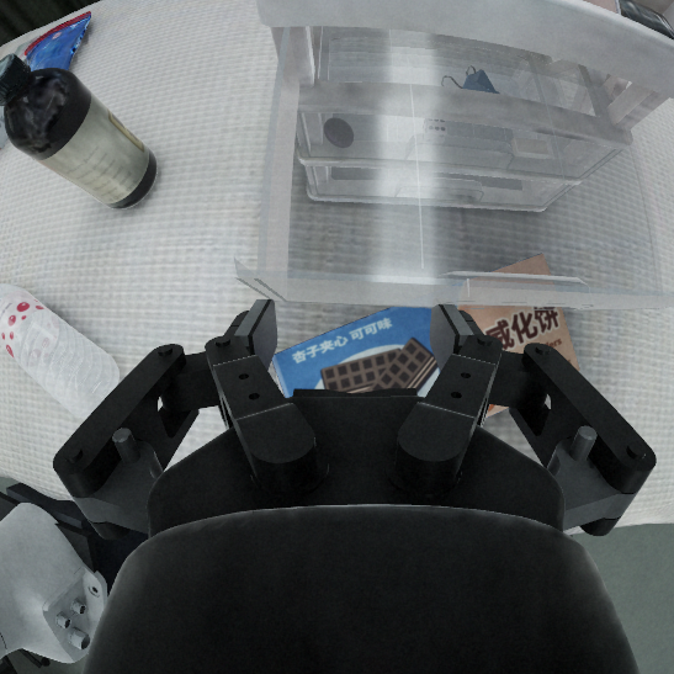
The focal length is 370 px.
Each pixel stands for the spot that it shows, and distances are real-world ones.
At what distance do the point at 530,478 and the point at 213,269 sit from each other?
0.928 ft

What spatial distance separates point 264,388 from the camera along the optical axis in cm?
8.0

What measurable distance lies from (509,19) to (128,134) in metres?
0.282

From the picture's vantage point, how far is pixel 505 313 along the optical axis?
0.236 meters

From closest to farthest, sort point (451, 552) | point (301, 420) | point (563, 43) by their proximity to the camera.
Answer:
point (451, 552)
point (301, 420)
point (563, 43)

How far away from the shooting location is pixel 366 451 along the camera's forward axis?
70 millimetres

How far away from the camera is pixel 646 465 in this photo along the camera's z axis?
0.182 ft

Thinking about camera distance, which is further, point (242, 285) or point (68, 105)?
point (242, 285)

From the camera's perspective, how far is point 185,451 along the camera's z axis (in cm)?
28.7

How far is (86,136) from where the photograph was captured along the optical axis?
0.621ft

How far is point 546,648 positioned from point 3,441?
511 millimetres

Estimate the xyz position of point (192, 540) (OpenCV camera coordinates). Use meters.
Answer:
(-0.013, 0.019, 0.028)

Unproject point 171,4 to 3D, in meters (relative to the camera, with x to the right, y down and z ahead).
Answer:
(-0.229, -0.440, 0.310)

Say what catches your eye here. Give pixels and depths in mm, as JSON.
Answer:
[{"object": "dark bottle", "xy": [96, 158], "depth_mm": 211}, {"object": "clear plastic water bottle", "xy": [15, 309], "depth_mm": 244}, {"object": "blue bag", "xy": [58, 56], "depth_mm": 289}]

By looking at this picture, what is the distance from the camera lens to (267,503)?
0.194 feet

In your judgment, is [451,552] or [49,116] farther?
[49,116]

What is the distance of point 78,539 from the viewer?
0.916 ft

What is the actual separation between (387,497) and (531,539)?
0.035m
